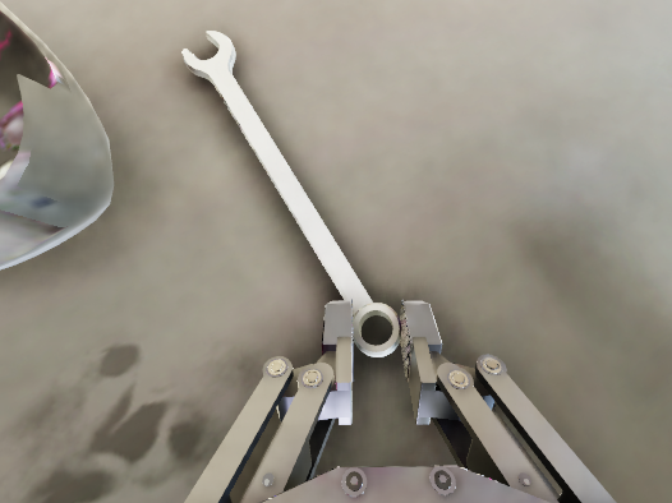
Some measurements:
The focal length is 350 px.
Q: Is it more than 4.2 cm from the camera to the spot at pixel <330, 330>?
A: Yes.
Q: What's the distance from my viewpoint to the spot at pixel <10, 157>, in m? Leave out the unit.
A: 0.116
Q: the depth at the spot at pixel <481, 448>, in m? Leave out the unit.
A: 0.081
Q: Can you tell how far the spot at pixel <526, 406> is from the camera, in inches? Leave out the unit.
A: 3.4
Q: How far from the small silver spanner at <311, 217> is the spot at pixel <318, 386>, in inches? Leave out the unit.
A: 2.4
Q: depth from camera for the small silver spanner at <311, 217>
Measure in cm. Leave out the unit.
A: 13.0
